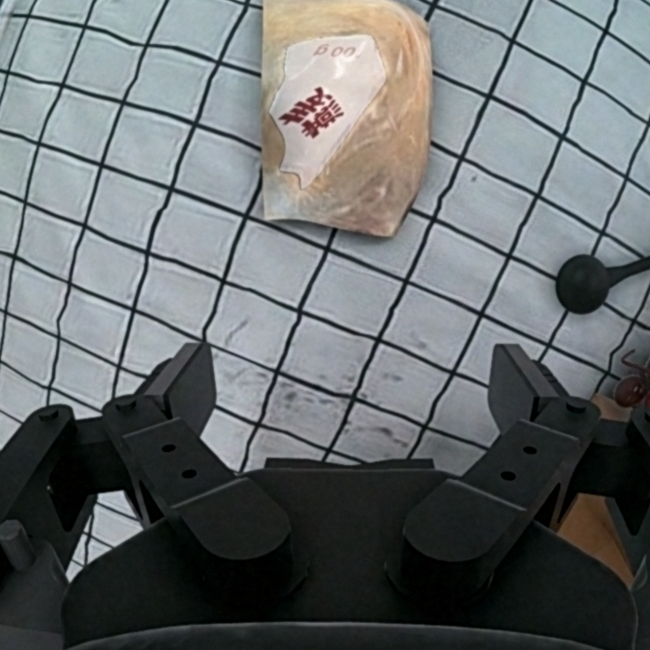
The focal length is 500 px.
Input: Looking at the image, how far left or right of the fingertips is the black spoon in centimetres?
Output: Right: 13.5 cm
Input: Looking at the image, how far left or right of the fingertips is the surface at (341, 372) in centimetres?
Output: Left: 0.7 cm
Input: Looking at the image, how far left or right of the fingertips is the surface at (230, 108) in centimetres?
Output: Left: 6.7 cm
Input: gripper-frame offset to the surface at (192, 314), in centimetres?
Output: Left: 9.4 cm, then down: 2.4 cm, then forward: 12.3 cm
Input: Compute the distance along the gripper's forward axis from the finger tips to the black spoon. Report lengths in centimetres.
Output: 11.4 cm
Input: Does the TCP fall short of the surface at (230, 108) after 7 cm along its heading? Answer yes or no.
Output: Yes
